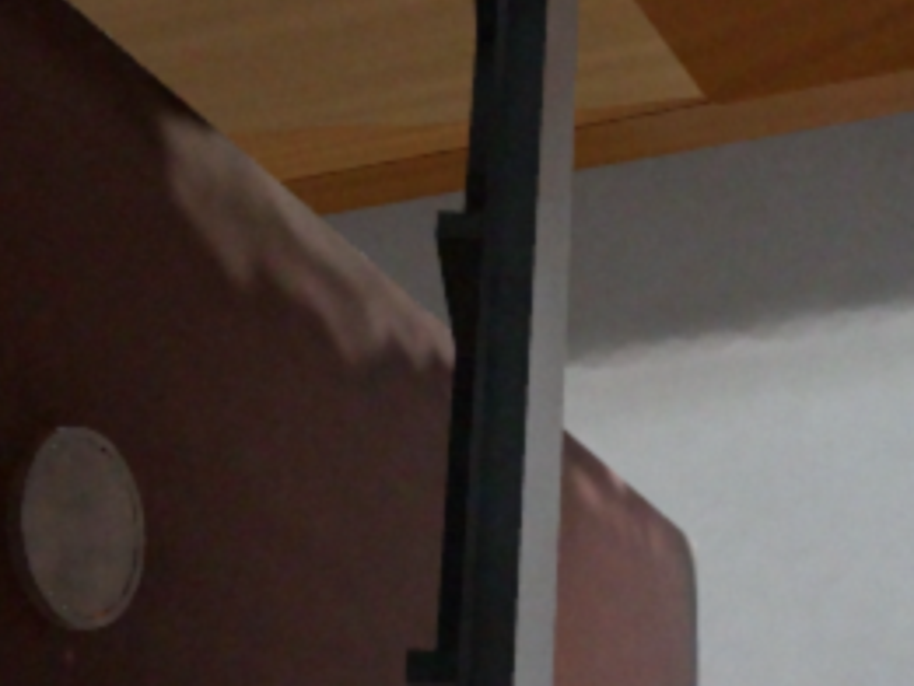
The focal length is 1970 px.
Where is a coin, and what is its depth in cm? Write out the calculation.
Location: (82, 523)
Edges: (75, 427), (75, 629)
Apparent size = 629 - 427 = 202 px
True size ≈ 2.0 cm
Distance from the camera = focal length * true size / apparent size = 1970 * 2.0 / 202 = 19.5 cm
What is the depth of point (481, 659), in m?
0.069
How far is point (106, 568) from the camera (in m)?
0.201
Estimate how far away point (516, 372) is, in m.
0.073
